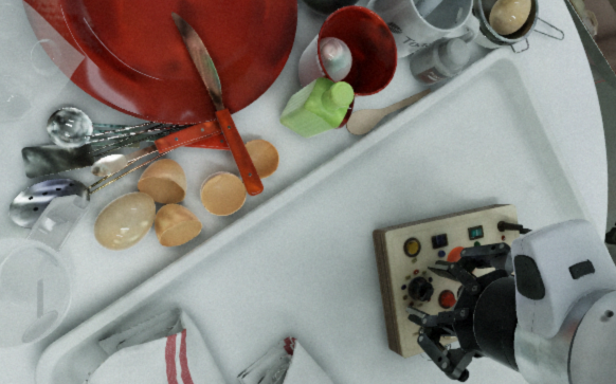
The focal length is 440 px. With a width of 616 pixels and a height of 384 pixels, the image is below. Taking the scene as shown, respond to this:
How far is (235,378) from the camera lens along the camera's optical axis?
1.543 feet

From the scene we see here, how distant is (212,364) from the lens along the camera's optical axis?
43.7cm

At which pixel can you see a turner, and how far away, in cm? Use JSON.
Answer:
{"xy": [50, 158], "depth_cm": 41.3}

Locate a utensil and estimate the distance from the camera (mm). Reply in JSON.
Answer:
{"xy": [204, 64], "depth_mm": 449}

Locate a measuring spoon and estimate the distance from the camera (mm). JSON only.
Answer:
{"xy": [46, 321], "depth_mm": 347}

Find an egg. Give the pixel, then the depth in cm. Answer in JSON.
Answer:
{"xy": [138, 209], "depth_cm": 40.5}

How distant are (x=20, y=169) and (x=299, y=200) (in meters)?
0.271

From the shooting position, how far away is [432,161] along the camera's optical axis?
55.8cm

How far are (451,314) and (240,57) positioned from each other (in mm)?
339

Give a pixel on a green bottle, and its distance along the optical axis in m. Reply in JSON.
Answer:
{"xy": [308, 109], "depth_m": 0.418}

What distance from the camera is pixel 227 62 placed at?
0.469m

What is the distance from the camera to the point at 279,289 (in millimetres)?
488

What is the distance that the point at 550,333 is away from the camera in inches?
11.46

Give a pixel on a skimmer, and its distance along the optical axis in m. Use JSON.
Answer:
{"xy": [30, 198], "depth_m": 0.408}

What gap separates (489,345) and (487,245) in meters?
0.113

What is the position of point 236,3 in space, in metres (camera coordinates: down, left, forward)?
(-0.202, 0.076, 0.474)

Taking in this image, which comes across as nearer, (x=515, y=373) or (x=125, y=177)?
(x=125, y=177)

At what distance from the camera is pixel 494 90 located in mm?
594

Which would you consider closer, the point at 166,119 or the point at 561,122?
the point at 166,119

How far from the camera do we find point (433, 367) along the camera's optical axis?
21.87 inches

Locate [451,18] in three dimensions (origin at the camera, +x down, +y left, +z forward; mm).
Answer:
(-196, -162, 496)

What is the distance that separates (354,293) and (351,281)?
0.014 metres

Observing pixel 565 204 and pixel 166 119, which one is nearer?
pixel 166 119
